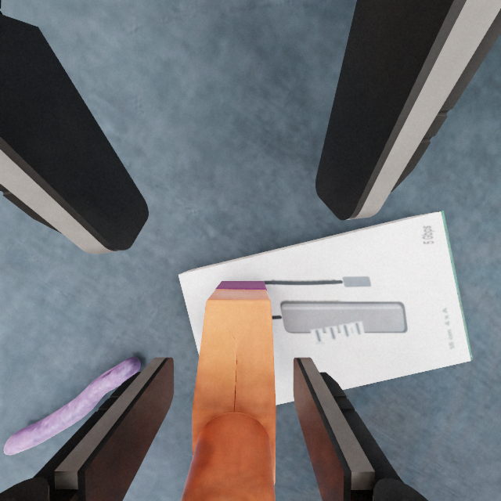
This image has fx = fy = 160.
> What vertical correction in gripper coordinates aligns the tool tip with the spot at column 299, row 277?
36 millimeters up
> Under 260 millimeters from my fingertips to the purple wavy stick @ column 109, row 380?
yes
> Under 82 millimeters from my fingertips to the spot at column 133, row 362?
no
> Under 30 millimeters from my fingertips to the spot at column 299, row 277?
no
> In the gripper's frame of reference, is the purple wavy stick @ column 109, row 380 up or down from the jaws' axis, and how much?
47 millimeters down
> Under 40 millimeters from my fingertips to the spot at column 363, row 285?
no
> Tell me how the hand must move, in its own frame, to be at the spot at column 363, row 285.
89 millimeters right, 30 millimeters up and 46 millimeters forward
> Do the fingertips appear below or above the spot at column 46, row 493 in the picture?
above
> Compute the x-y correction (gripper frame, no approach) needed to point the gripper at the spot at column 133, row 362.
89 millimeters left and 37 millimeters down
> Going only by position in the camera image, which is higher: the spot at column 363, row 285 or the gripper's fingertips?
the spot at column 363, row 285
